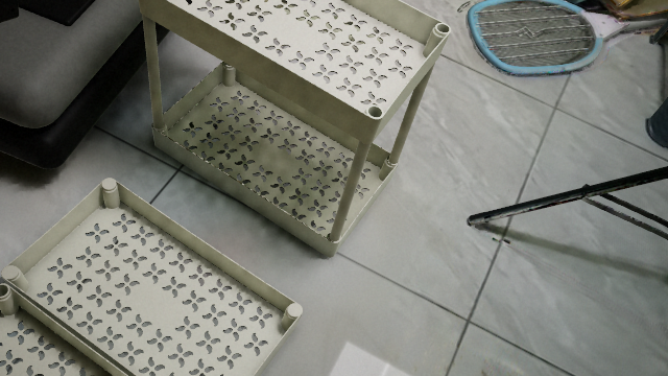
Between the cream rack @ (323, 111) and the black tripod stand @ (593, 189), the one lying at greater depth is the black tripod stand.
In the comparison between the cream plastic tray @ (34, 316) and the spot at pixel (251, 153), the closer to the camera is the cream plastic tray @ (34, 316).
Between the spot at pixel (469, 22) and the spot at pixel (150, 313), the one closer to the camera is the spot at pixel (150, 313).
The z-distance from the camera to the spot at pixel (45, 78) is 34.1 inches.
